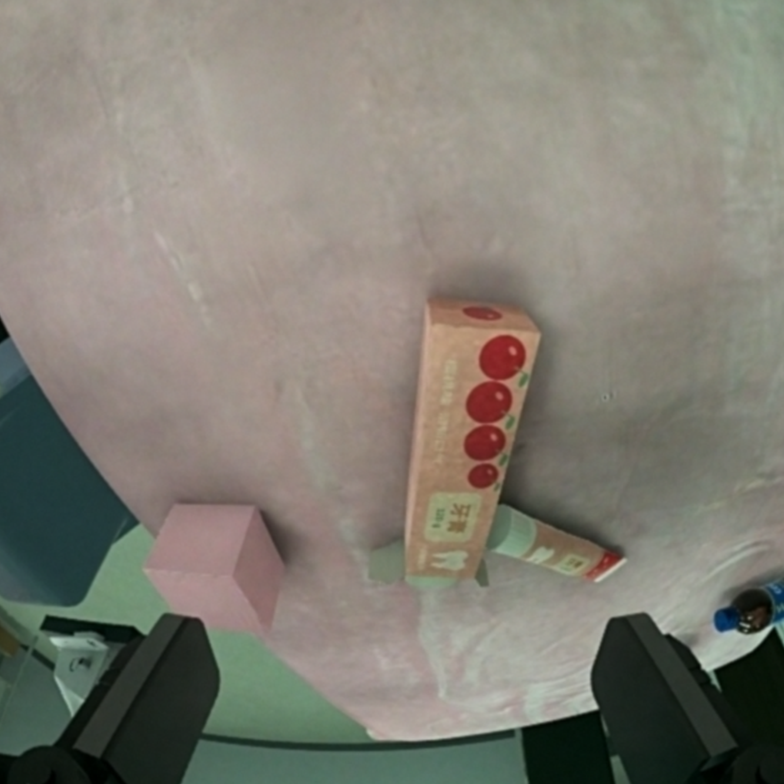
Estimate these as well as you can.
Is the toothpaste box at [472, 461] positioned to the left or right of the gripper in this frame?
Right.
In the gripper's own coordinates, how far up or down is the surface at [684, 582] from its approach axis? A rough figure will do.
7 in down.
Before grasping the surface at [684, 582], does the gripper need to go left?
No.
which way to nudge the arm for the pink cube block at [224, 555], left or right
Left.
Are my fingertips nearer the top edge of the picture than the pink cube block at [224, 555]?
No.
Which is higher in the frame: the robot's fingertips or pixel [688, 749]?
The robot's fingertips.
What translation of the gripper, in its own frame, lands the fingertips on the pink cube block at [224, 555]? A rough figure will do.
4 in to the left / 3 in down / 6 in forward.
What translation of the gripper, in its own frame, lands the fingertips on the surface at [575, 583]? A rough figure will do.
6 in to the right / 6 in down / 9 in forward.
